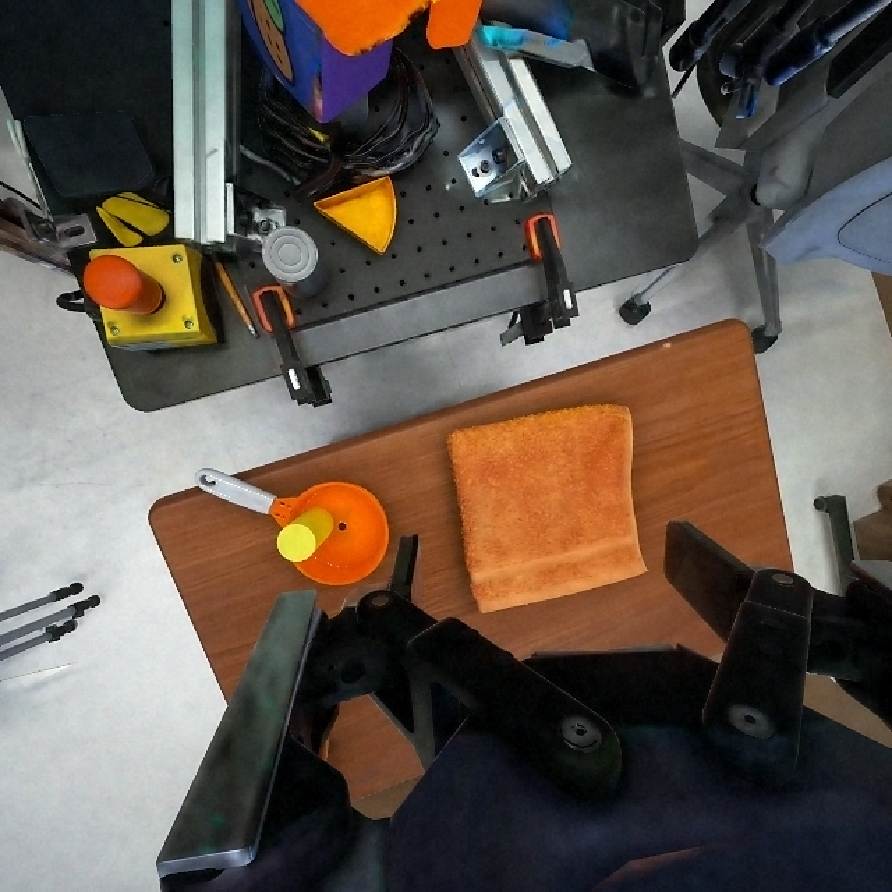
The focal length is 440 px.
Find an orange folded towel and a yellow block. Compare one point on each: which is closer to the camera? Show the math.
Orange folded towel: at (545, 509), depth ≈ 40.1 cm
Yellow block: at (297, 533), depth ≈ 33.7 cm
Compare the depths: 33.7 < 40.1
Closer to the camera: yellow block
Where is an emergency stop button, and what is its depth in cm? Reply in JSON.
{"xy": [119, 282], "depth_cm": 30.7}
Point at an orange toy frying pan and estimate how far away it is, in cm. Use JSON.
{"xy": [363, 542], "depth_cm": 40.0}
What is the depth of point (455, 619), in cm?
9.4
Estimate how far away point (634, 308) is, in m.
1.14
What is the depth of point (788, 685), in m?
0.07
